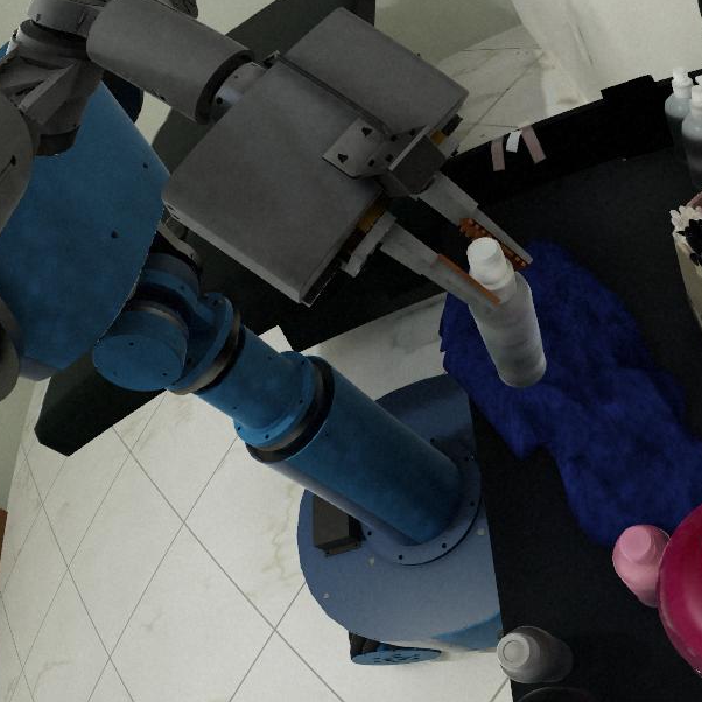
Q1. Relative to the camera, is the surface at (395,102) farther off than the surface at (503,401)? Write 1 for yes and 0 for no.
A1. 0

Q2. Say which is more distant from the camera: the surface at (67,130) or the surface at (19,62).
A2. The surface at (67,130) sits farther back.

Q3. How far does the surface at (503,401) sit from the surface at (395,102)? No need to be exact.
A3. I'd say 25 centimeters.

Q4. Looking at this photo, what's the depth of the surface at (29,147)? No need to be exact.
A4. It's roughly 20 centimeters from the lens.

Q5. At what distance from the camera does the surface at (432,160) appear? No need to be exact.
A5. It's 24 centimeters away.

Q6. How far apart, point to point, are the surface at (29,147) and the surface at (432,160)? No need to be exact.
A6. The distance is about 17 centimeters.

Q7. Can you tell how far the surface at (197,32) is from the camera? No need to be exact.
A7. Approximately 26 centimeters.

